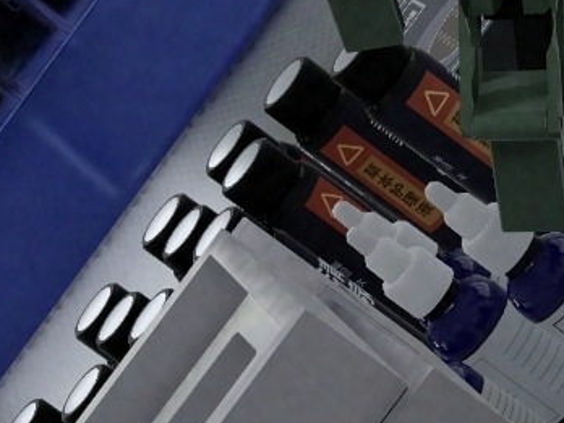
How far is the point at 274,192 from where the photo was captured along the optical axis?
1917mm

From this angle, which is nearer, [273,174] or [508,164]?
[508,164]

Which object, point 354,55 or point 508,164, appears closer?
point 508,164

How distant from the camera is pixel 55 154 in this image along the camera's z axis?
248.6 centimetres

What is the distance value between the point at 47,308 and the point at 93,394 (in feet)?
1.978

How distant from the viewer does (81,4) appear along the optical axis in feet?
8.277

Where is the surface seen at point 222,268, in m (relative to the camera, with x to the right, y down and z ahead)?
(-0.018, 0.018, 1.549)

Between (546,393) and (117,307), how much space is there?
0.763 ft

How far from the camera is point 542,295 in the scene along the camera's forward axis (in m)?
1.730

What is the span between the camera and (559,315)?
173.2cm

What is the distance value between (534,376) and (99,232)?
2.459 feet

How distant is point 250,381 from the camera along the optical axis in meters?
1.428

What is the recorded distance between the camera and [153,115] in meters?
2.500

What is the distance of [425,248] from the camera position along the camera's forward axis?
71.24 inches

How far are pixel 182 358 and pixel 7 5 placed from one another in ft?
3.220

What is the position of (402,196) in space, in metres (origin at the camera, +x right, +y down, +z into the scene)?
(0.047, -0.006, 1.953)

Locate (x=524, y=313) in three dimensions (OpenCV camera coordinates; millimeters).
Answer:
(85, 36, 1739)

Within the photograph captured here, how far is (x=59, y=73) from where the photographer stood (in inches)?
97.44

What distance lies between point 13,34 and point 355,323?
3.303ft

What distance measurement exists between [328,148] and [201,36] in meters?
0.560
